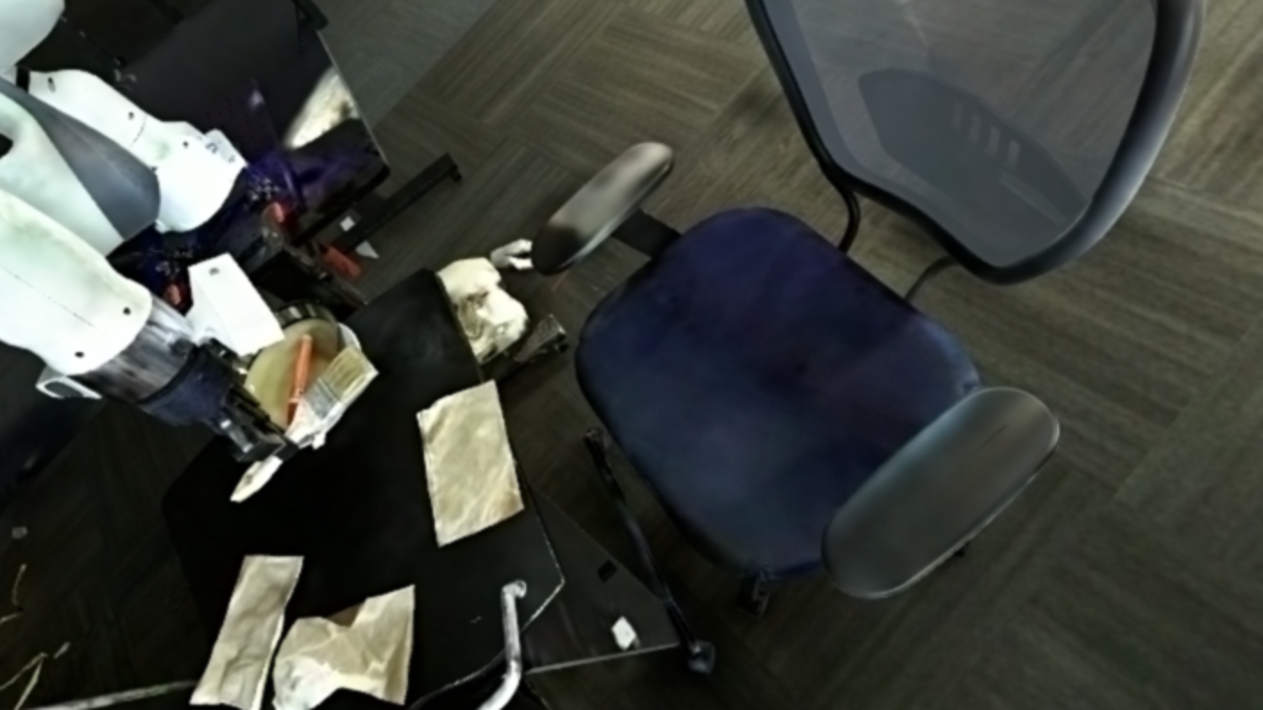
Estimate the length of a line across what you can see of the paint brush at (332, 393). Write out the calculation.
True span ~ 11.7 cm
Opposite edges: (295, 441), (362, 356)
Span in pixels = sqrt((362 - 295)**2 + (441 - 356)**2) = 108 px
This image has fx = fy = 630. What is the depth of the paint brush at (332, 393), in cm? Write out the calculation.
Distance = focal length * true span / span in pixels = 630 * 11.7 / 108 = 68.2 cm
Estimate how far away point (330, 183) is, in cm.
100.1
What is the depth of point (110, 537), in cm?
200.1
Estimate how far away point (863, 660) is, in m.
1.09
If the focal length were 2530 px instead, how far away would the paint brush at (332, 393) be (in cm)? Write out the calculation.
Distance = focal length * true span / span in pixels = 2530 * 11.7 / 108 = 274.1 cm
